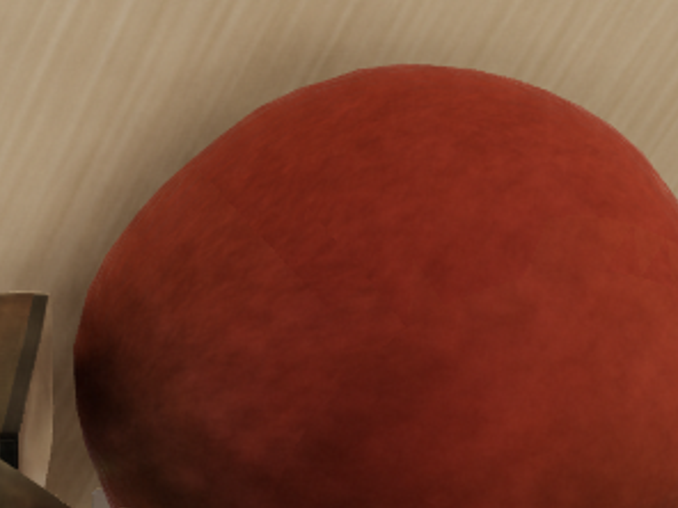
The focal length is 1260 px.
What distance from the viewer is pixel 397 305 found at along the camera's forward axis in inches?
4.91

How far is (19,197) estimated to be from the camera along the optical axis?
0.541 ft

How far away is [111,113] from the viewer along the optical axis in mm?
165

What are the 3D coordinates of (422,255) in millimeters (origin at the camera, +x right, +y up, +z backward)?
(8, 0, -126)

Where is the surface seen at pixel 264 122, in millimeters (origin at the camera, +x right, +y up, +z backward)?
(-9, 15, -146)

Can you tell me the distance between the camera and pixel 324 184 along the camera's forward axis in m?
0.132

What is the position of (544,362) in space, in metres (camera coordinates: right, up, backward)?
(0.020, -0.011, -0.125)

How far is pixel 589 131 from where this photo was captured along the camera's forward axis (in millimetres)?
139

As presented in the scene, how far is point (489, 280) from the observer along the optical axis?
0.413 ft

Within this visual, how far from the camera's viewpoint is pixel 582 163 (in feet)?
0.438

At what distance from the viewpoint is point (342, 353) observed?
4.93 inches

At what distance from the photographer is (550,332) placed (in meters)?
0.125
